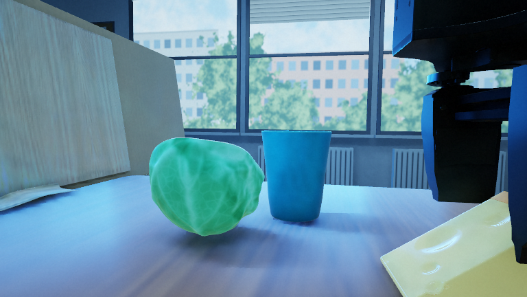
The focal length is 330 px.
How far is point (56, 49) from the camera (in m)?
0.294
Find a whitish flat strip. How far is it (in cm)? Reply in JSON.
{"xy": [9, 203], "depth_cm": 22.0}
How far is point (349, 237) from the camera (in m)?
0.171
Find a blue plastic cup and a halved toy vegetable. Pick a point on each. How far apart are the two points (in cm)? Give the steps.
Blue plastic cup: pixel (292, 172), depth ≈ 18.9 cm
Halved toy vegetable: pixel (217, 199), depth ≈ 14.2 cm
Gap in the image plane ≈ 3.7 cm
Depth gap = 18.9 - 14.2 = 4.7 cm
Distance = √(gap in the image plane² + depth gap²) = √(3.7² + 4.7²) = 6.0 cm
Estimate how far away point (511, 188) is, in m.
0.089
